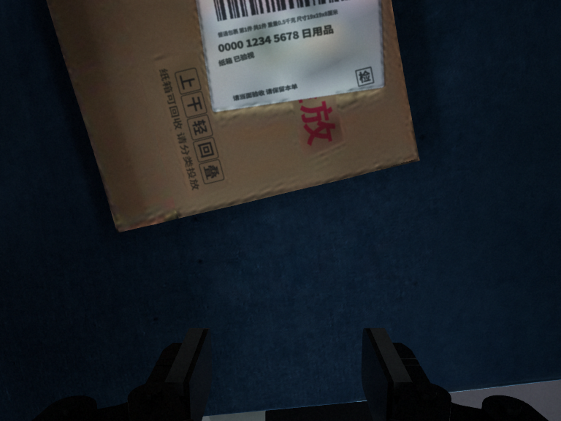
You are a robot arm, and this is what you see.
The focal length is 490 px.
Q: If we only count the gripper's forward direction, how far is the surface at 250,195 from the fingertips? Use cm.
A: 13.7 centimeters
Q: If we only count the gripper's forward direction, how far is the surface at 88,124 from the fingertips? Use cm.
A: 13.5 centimeters
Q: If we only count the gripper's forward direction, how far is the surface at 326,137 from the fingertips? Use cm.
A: 13.6 centimeters
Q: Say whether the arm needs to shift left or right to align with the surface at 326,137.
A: Right
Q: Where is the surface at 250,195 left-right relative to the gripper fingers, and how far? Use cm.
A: Left: 2.0 centimeters
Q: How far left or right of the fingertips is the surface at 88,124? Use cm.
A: Left: 11.3 centimeters
